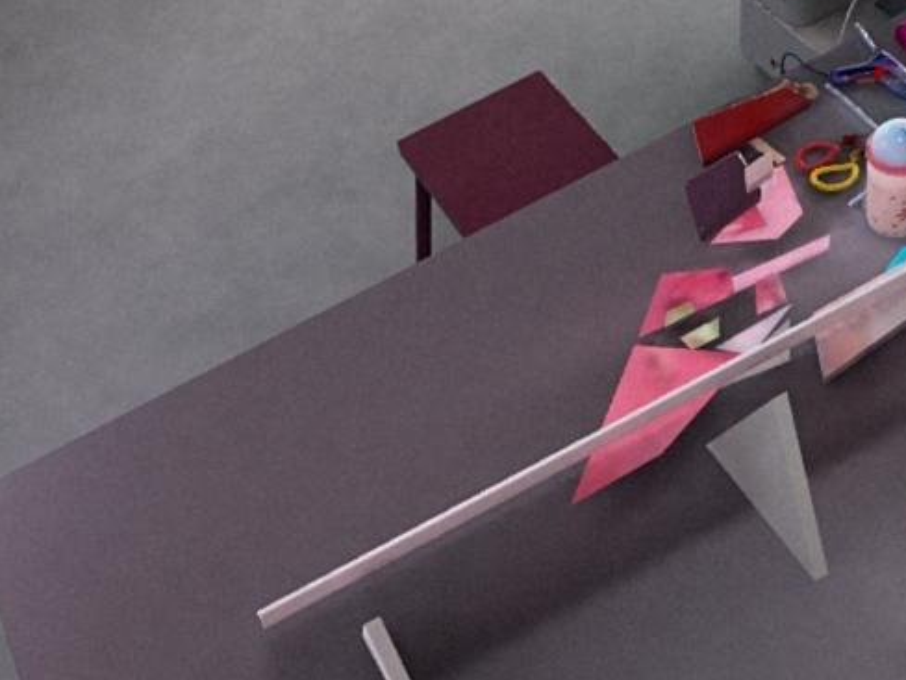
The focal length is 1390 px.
(1) Roughly how far is the pink paper scrap seen at (675,286) from the red pouch seen at (716,130) in the actual scene, in centimetres? Roughly is fine. Format: JSON
Solution: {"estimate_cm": 31}
(2) The dark purple block seen at (719,204), length end to end, in centimetres? Roughly is fine. Format: JSON
Solution: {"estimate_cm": 15}
(3) Estimate the camera's range to the cream cylindrical container seen at (899,214). (in centimetres) Roughly is fine. Format: JSON
Solution: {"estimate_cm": 207}
(4) Checking: how far is the pink paper scrap seen at (675,286) from my camera right now, in centimetres? Roughly is fine. Format: JSON
Solution: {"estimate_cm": 214}
(5) Please determine how far apart the cream cylindrical container seen at (899,214) and the dark purple block seen at (719,204) are. (in centimetres) Roughly is fine. Format: JSON
Solution: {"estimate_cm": 26}
